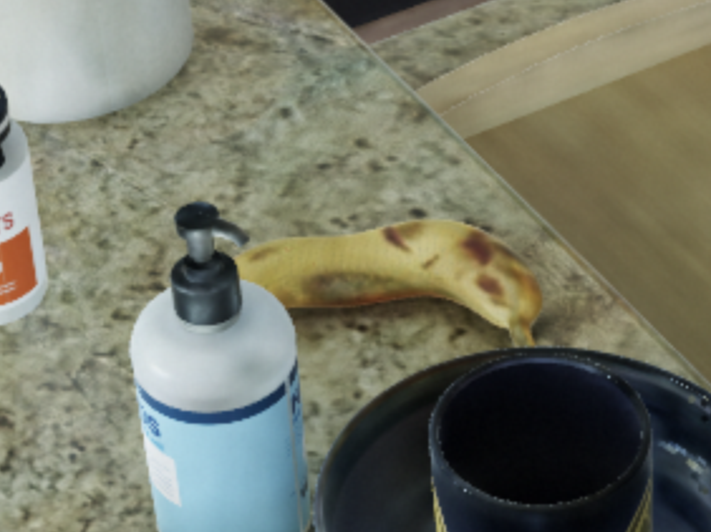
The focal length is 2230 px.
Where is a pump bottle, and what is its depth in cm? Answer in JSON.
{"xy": [202, 505], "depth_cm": 92.3}
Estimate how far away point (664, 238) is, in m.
1.216
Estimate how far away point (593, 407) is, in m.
0.881
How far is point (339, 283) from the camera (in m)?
1.063
